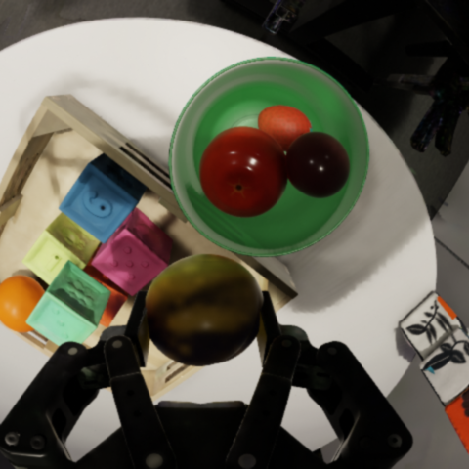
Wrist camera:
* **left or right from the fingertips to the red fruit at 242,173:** right
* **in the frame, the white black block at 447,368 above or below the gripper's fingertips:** below
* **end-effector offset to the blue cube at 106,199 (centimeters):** 8.3 to the left, then 2.4 up, then 10.4 forward
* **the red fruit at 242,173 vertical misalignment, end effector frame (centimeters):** 5.1 up
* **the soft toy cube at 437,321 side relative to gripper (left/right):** right
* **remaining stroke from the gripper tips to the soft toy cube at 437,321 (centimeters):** 11.7
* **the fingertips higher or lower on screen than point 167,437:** higher
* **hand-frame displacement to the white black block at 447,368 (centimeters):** 31.0 to the right, then 17.0 down, then 4.5 forward
